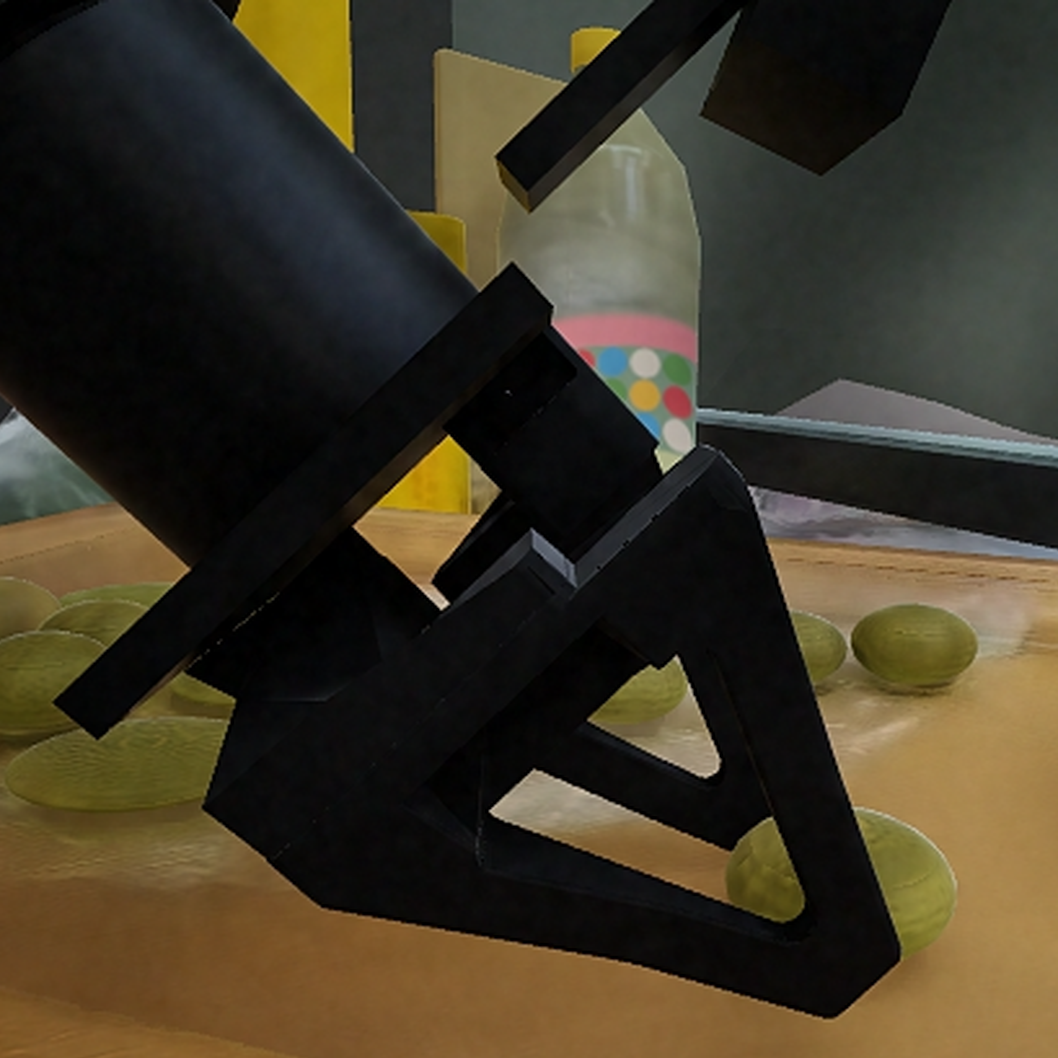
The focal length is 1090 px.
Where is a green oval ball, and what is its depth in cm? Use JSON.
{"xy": [937, 658], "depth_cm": 31.7}
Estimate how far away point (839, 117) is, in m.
0.148
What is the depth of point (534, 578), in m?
0.114
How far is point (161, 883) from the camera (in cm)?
20.0
